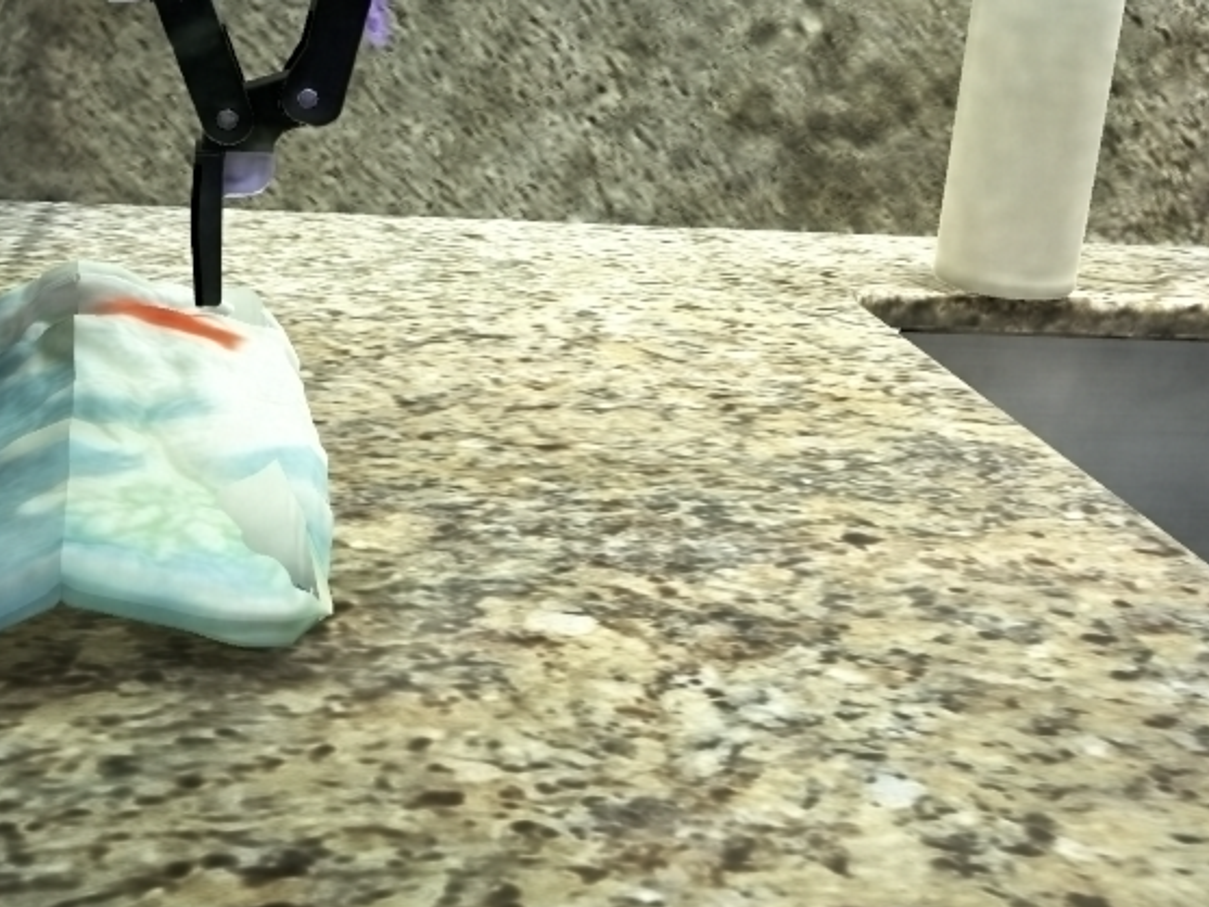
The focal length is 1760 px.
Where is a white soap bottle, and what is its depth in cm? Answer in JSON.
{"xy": [1012, 116], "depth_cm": 73.5}
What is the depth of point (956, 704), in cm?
37.8
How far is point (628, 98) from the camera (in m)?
0.84
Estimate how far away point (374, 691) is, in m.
0.36
